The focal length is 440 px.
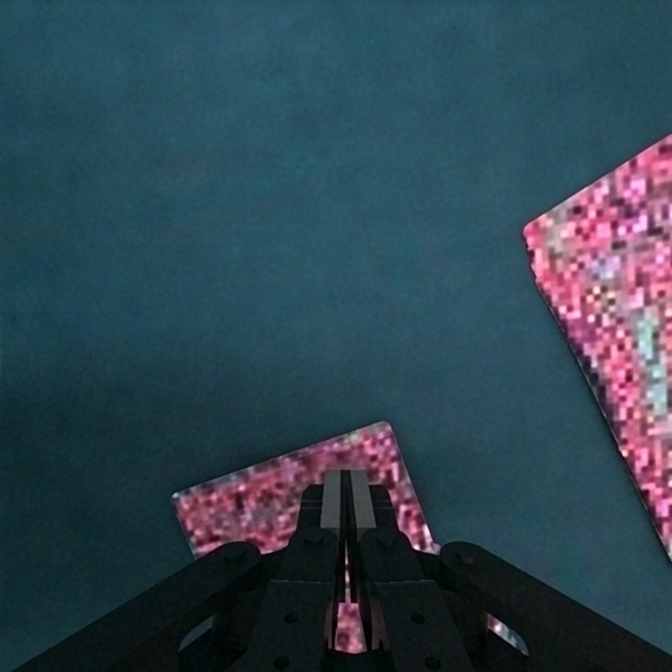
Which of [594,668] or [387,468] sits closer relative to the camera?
[594,668]

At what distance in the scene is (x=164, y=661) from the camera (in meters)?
0.083

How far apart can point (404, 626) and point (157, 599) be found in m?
0.049

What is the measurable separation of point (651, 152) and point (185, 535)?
21.0cm

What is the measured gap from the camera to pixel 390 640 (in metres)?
0.073

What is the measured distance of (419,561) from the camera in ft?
0.356

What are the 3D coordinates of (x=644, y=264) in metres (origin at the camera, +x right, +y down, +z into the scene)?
(0.104, -0.024, 0.150)

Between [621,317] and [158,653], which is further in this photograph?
[621,317]

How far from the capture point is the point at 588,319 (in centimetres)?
15.3

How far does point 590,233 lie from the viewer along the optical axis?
15.0 cm

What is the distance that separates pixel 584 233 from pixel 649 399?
0.207 ft

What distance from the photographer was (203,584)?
9.3 centimetres

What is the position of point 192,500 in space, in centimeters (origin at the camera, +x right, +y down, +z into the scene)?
(-5.4, 6.1, 16.5)

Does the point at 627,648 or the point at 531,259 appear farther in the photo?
the point at 531,259

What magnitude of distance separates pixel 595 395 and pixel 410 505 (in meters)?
0.077

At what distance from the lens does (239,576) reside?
0.096 meters

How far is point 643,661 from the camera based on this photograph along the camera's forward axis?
0.075m

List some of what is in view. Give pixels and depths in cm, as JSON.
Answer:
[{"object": "pink speckled rectangle", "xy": [656, 433], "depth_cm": 15.8}]
